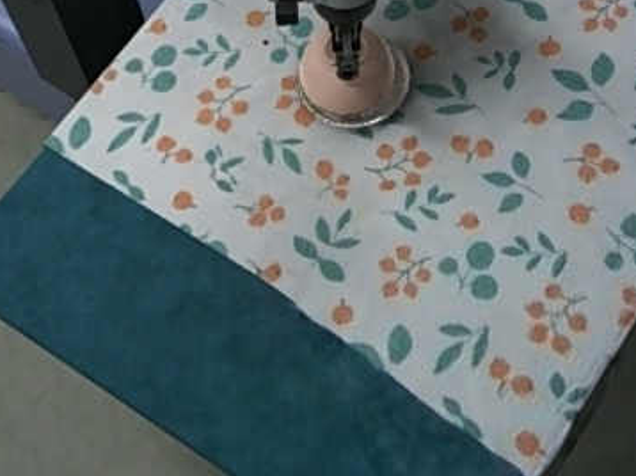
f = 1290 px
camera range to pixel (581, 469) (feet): 7.1
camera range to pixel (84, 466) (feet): 7.3
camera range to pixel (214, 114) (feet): 5.4
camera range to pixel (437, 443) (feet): 4.8
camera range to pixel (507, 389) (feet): 4.9
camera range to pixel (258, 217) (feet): 5.2
